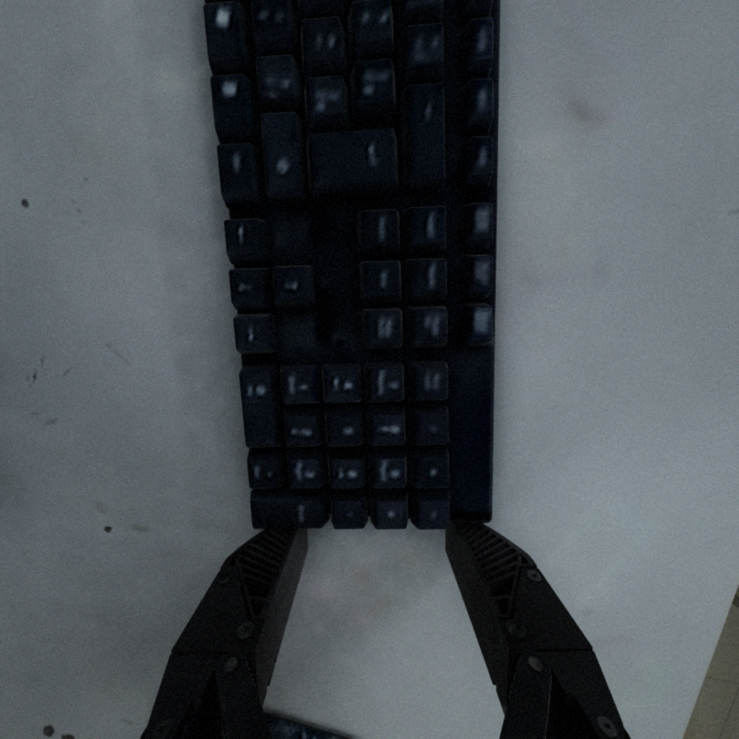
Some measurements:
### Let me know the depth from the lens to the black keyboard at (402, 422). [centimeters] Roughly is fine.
13 centimeters

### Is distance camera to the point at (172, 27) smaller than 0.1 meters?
nope

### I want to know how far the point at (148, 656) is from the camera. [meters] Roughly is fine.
0.17 meters

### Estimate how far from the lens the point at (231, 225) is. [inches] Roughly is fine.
5 inches

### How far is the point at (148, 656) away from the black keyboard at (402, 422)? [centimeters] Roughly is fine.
21 centimeters

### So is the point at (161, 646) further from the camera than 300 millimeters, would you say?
nope

